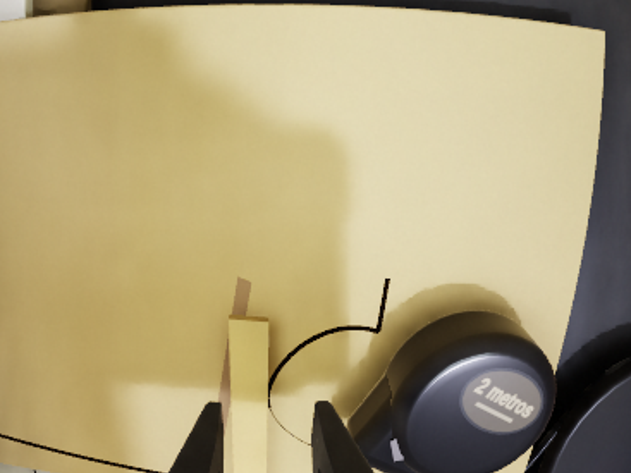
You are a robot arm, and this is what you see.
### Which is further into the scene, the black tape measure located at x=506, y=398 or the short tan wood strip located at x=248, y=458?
The short tan wood strip

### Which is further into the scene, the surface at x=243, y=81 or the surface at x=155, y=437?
The surface at x=155, y=437

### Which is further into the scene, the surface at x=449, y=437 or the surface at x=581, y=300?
The surface at x=581, y=300

